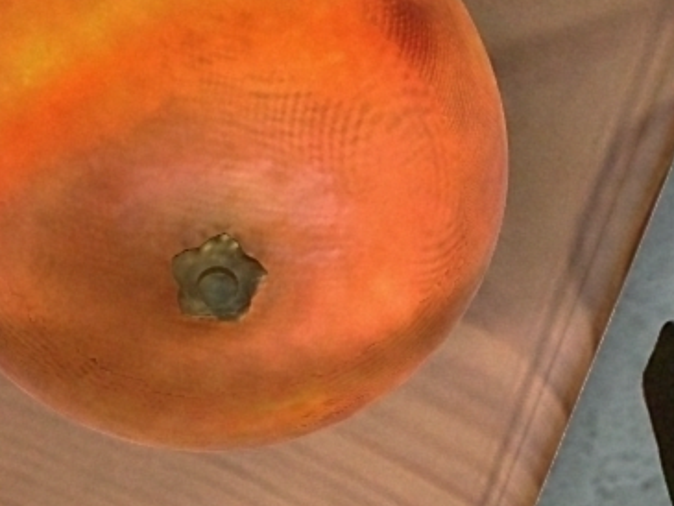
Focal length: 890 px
> The spot at pixel 445,373 vs the orange at 104,102: how much deeper into the scene is the first, in mm? Return JSON.
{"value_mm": 96}
> quick check: the spot at pixel 172,60 or the spot at pixel 606,21 closer to cam? Return JSON.
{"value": "spot at pixel 172,60"}
> I need to know: is the spot at pixel 636,120 over 70 millimeters from the camera? Return JSON.
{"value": true}
> How far does the spot at pixel 152,224 lie from the point of view of this shot, in mm? Return JSON.
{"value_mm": 81}
> Quick one: depth of the spot at pixel 104,337, in mm? Return JSON.
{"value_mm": 85}
> please estimate depth for the spot at pixel 36,23
[mm] Return JSON.
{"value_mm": 80}
> How far is the orange at 104,102 from the spot at pixel 172,60, in mm? Return JSON.
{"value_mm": 7}
